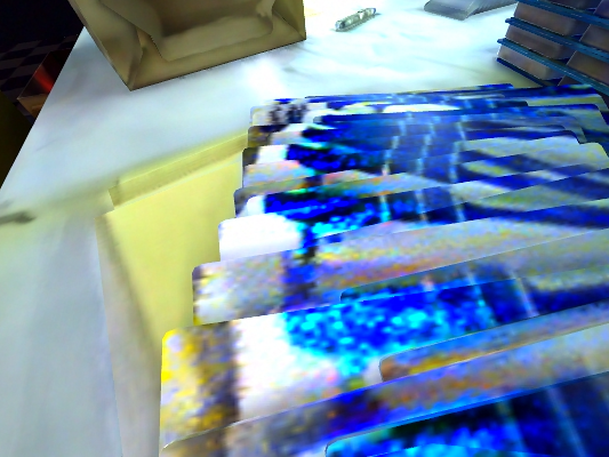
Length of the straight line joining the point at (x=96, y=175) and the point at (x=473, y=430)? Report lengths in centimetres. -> 23.2 cm.
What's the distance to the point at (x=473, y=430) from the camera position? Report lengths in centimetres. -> 6.2 cm.
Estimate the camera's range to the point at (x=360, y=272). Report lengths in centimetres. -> 8.9 cm.
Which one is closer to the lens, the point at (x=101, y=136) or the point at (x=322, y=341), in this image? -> The point at (x=322, y=341).
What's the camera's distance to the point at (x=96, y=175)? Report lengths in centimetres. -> 18.3 cm.
